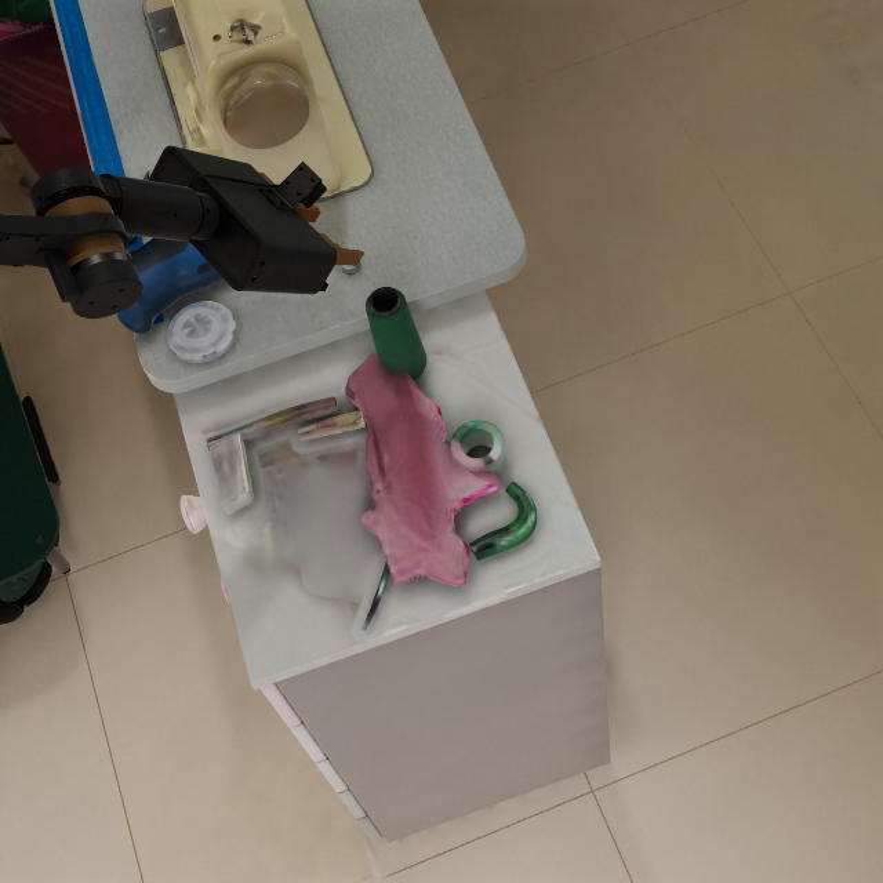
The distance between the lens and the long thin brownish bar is 1.3m.
